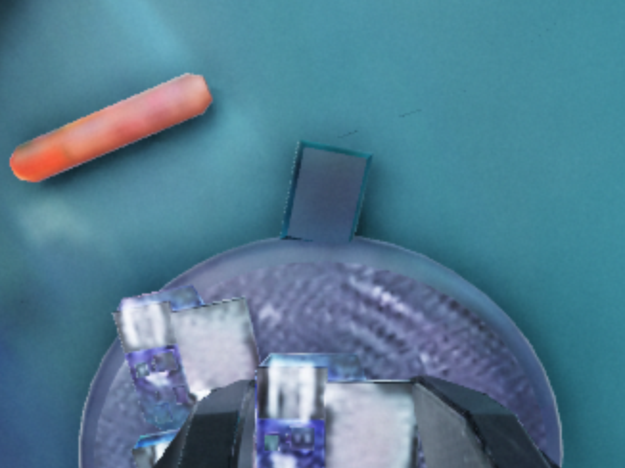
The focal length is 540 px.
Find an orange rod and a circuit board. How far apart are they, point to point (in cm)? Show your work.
Orange rod: at (62, 152), depth ≈ 11.8 cm
Circuit board: at (347, 424), depth ≈ 10.3 cm
Offset across the image ≈ 8.2 cm
Depth offset = 11.8 − 10.3 = 1.5 cm
Total distance = √(offset across the image² + depth offset²) = √(8.2² + 1.5²) = 8.3 cm
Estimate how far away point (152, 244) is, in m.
0.132
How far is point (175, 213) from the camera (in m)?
0.130
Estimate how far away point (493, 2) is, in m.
0.116
